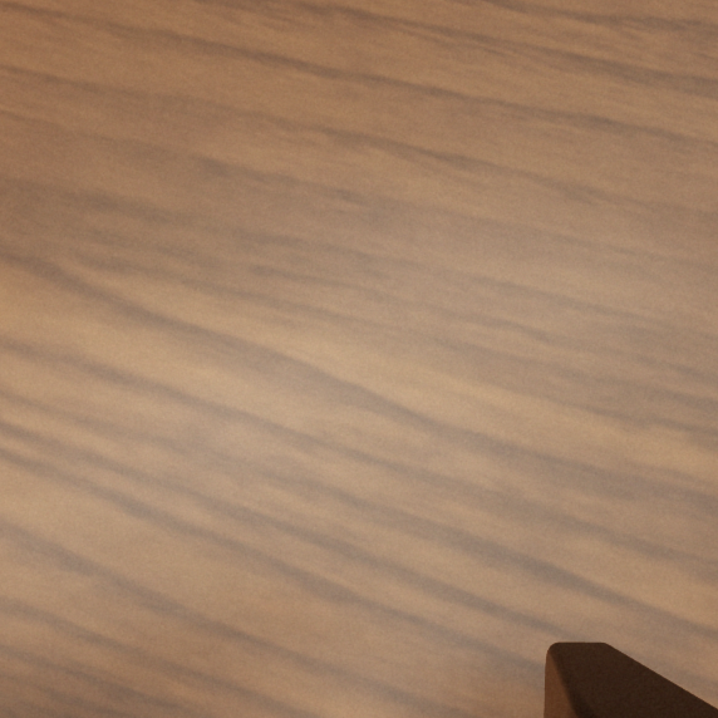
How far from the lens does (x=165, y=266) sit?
8.55 inches

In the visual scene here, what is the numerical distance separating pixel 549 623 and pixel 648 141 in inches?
2.72

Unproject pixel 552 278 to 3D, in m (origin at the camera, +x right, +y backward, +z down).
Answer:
(0.027, -0.215, -0.011)

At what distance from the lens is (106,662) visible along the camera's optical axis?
20.8 cm

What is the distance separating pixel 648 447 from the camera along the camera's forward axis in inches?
8.31

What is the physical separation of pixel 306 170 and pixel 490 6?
36mm

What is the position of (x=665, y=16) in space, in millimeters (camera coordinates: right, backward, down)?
(44, -222, -49)

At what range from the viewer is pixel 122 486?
0.696 ft

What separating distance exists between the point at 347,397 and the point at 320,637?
0.033 m

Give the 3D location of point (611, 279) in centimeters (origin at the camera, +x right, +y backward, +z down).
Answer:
(3.5, -21.5, -1.1)

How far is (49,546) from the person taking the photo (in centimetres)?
21.1

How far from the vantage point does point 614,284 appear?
0.215m

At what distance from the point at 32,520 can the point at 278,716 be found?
43mm

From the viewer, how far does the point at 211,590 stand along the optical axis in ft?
0.687

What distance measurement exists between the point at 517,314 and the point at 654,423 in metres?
0.024

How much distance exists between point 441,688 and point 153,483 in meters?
0.048

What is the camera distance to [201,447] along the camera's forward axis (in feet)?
0.698

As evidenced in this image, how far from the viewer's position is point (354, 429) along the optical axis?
0.213 m
